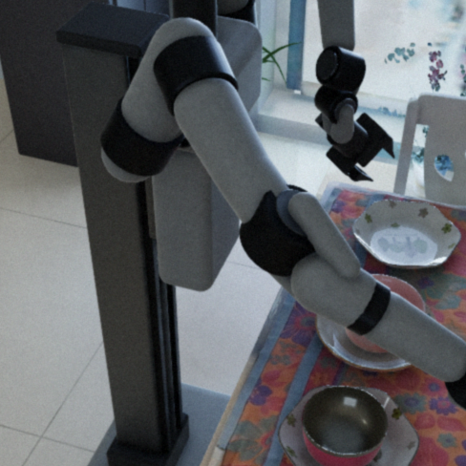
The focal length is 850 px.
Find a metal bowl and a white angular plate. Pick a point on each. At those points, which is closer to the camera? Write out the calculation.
Metal bowl: at (339, 420), depth ≈ 125.2 cm
White angular plate: at (393, 228), depth ≈ 163.1 cm
Compare the depths: 125.2 < 163.1
Answer: metal bowl
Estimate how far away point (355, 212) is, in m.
1.671
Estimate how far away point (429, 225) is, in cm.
163.2
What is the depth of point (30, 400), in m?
2.217
